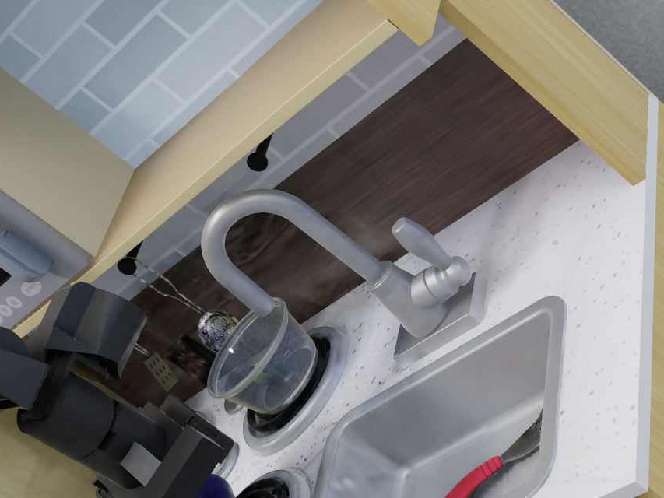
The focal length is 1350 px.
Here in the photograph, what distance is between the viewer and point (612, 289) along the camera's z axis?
95.0 centimetres

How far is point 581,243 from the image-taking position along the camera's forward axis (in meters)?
1.020

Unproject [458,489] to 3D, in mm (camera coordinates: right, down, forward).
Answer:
(98, 185, 1043)

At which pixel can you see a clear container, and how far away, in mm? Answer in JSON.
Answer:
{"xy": [288, 345], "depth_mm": 1180}

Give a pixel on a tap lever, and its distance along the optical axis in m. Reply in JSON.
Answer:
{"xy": [407, 232], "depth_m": 1.036}

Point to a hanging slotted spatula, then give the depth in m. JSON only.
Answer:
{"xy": [172, 382], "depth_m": 1.337}

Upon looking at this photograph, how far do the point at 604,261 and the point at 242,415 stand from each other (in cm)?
46.7

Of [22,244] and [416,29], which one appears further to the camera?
[22,244]

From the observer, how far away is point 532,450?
40.24 inches

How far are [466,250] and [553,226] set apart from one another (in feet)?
0.365

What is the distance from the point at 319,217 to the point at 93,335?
0.642 ft

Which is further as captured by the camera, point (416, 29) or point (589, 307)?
point (589, 307)

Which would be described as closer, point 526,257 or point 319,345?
point 526,257

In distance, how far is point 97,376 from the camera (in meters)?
1.033

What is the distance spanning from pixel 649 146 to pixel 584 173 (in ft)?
0.214

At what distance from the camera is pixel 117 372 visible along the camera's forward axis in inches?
40.78

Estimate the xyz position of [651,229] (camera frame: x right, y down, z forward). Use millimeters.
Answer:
(228, -14, 972)

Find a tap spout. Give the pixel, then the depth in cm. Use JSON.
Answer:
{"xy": [226, 278], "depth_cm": 107.3}

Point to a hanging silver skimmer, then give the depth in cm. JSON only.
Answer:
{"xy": [232, 323], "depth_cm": 127.3}

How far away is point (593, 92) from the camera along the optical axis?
101.4 centimetres

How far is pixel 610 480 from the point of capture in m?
0.825

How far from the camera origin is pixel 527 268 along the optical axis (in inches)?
41.75
